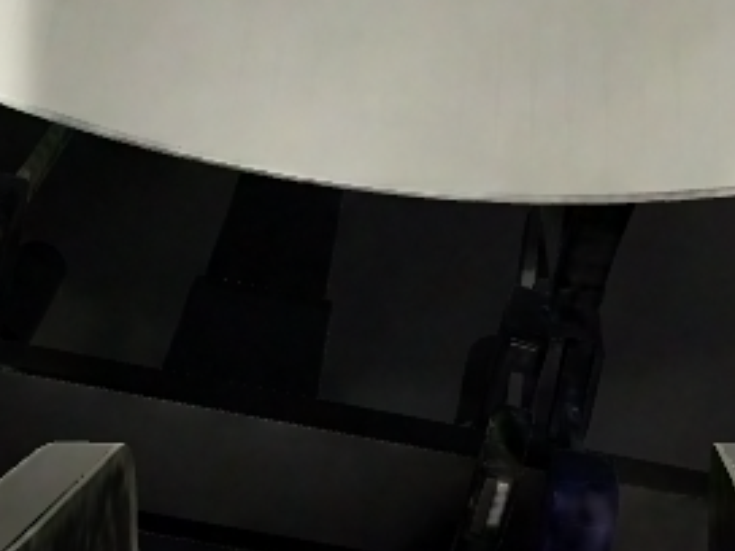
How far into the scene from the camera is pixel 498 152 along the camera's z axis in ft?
1.645

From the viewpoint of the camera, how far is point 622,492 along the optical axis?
56.7 cm

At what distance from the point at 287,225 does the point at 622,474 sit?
50.6 cm

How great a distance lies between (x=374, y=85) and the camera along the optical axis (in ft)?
1.629

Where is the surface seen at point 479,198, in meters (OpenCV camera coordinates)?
(0.033, -0.023, 0.506)

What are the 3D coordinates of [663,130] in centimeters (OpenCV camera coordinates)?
(8.5, -4.2, 49.7)

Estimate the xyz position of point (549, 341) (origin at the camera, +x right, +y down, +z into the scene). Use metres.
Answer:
(0.063, 0.023, 0.593)

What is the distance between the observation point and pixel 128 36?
19.52 inches

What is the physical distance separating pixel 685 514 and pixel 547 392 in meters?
0.065

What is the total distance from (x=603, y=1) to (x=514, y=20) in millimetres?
26

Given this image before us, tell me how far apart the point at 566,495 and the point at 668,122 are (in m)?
0.114

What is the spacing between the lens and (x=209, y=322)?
0.888m

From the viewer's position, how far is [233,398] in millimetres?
571

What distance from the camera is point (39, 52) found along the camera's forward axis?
1.636 feet

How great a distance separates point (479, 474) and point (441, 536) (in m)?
0.067

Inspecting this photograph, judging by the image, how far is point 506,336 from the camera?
0.582m

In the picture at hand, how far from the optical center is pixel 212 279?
0.941m
